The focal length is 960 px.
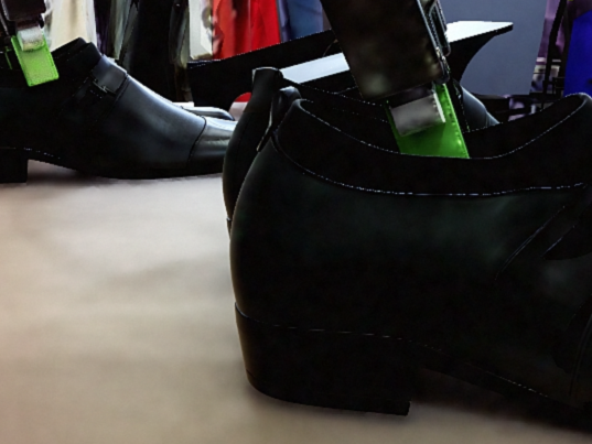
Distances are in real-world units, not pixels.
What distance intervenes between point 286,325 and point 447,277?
0.189ft

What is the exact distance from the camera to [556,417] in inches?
12.51

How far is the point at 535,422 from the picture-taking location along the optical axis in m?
0.314

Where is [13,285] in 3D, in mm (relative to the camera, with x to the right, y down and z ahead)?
(-138, 31, 472)

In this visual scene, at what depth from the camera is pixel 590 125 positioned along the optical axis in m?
0.307

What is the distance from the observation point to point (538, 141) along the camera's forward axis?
30.1cm

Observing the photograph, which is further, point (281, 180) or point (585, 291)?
point (281, 180)

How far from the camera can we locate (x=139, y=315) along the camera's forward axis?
0.426 m

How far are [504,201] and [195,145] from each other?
0.505m

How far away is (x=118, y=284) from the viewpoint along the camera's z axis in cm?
47.4

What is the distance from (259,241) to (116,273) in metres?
0.195

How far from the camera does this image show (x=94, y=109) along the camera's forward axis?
0.745 metres

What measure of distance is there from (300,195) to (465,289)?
2.40 inches

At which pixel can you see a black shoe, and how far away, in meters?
(22, 126), 0.730 meters

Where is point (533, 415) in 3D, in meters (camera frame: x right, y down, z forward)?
(0.080, 0.065, 0.319)

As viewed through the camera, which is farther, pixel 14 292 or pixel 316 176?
pixel 14 292

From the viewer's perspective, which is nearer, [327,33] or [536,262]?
[536,262]

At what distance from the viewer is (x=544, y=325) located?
292 millimetres
